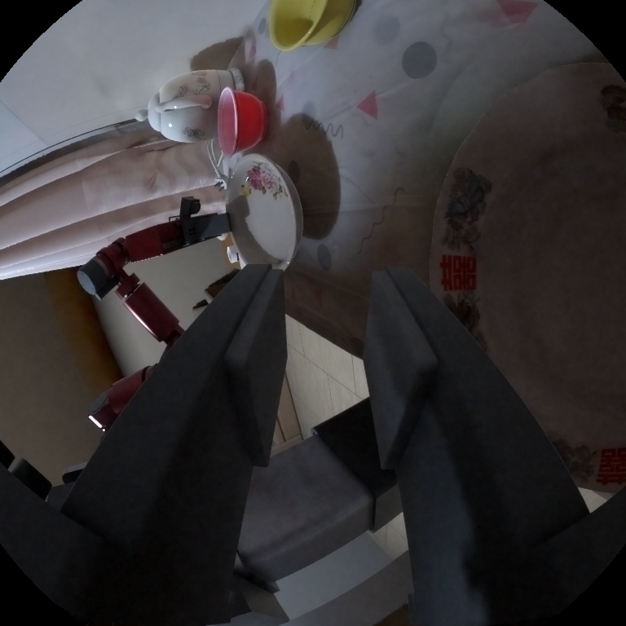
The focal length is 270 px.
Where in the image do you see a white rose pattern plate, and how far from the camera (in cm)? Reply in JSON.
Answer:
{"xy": [264, 189], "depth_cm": 30.6}

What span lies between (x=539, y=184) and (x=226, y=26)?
0.521 metres

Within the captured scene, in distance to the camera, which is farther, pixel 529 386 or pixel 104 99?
pixel 104 99

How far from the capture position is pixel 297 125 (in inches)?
10.54

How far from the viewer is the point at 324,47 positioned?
0.176 meters

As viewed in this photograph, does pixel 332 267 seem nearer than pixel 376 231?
No

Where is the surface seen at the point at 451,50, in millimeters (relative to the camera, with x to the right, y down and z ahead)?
(88, -167, 94)

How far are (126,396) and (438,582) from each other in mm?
610

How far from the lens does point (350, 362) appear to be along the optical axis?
1.837 meters

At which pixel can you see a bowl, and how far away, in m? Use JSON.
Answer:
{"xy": [233, 124], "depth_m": 0.363}

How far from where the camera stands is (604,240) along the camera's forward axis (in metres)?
0.069

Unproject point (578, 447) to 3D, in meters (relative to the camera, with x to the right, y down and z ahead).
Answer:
(0.145, 0.074, 0.080)

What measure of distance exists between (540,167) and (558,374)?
0.371 feet

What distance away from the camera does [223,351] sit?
0.033 meters

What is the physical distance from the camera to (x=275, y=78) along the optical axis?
0.879 feet

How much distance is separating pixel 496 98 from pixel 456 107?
0.096ft

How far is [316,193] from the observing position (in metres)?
0.286

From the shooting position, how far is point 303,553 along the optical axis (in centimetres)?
25.5

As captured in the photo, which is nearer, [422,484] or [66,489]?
[422,484]
